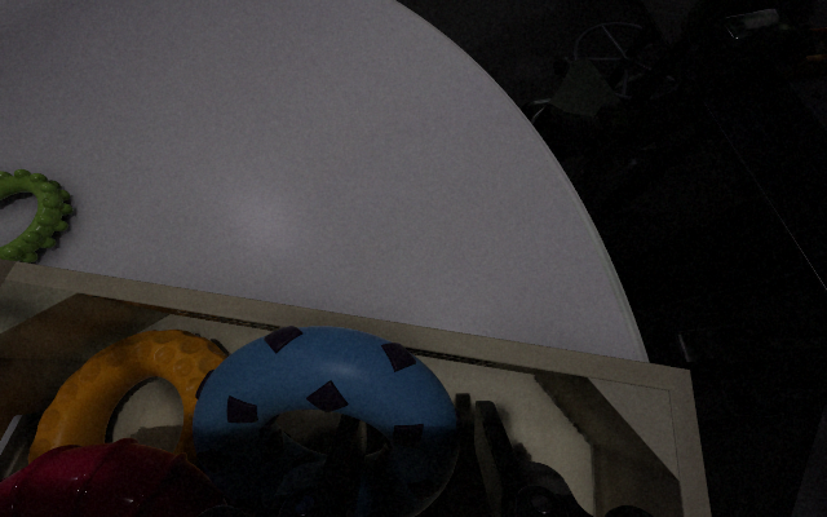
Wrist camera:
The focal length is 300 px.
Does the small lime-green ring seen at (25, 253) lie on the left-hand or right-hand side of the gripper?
left
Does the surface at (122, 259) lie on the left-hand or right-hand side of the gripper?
left
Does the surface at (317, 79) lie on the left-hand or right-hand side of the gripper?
left
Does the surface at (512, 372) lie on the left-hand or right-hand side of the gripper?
right
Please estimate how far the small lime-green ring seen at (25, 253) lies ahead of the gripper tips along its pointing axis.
6.6 cm
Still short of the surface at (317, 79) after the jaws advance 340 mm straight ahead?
no
